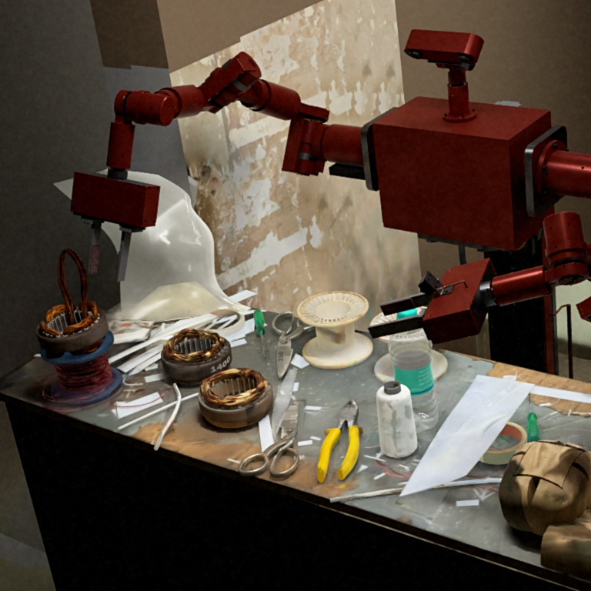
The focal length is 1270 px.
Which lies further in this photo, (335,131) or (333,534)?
(335,131)

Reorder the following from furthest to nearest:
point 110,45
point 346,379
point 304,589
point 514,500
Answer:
point 110,45
point 346,379
point 304,589
point 514,500

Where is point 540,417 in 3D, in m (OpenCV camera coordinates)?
(0.417, 0.208, 2.166)

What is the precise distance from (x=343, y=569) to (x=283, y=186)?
107.3 cm

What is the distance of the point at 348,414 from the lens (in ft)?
7.29

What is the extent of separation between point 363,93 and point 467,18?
1.594 ft

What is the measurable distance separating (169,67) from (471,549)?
1.19m

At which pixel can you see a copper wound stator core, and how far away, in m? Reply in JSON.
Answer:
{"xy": [87, 322], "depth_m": 2.352}

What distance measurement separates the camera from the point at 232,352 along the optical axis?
8.248 feet

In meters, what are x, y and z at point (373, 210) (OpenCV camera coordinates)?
(0.197, -0.215, 3.213)

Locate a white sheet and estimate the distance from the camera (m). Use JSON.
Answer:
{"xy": [461, 446], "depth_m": 2.073}

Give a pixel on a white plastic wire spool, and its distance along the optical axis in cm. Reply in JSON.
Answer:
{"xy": [342, 306], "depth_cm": 245.0}

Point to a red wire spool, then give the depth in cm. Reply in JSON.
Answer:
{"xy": [80, 373], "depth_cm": 239.8}

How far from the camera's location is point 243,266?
9.381 feet

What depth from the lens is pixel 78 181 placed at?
2298mm

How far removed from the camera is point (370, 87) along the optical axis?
310.2 centimetres

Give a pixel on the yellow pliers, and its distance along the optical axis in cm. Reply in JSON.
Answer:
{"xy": [332, 435], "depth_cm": 216.0}

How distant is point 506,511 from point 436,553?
0.505 ft

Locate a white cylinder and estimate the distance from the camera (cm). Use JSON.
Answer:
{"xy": [391, 416], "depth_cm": 207.7}

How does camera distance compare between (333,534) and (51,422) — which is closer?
(333,534)

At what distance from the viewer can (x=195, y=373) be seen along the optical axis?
94.10 inches

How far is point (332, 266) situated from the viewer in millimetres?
3121

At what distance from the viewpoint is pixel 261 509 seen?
2180 millimetres
